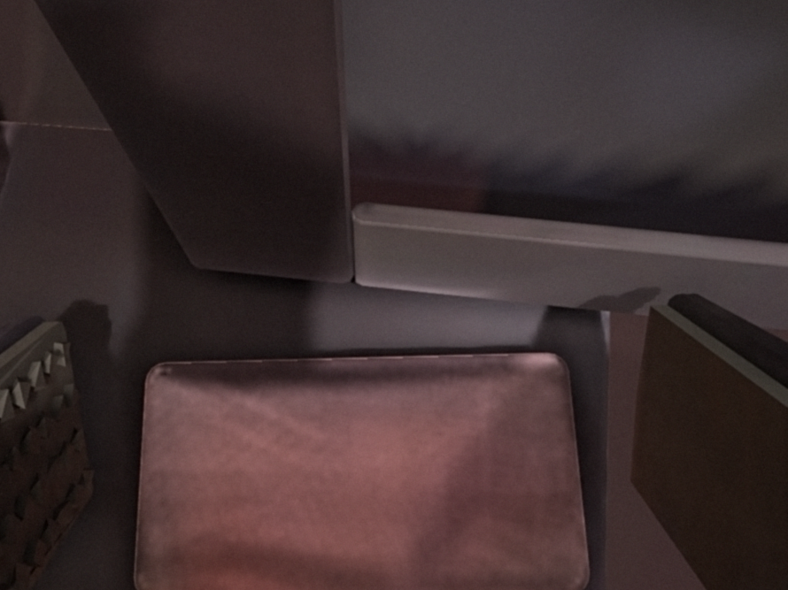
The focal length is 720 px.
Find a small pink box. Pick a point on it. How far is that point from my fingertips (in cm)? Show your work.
Where the fingertips would meet: at (355, 401), depth: about 9.3 cm
Small pink box: at (264, 497), depth: about 9.9 cm
Ahead = object depth - fingertip depth = 9.9 - 9.3 = 0.6 cm
Right of the fingertips: about -1.2 cm
Down from the fingertips: about 1.4 cm
Straight-line distance = sqrt(ahead^2 + right^2 + down^2) = sqrt(0.6^2 + (-1.2)^2 + 1.4^2) = 1.9 cm
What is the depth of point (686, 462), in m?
0.078
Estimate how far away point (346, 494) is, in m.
0.099
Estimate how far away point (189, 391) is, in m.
0.104
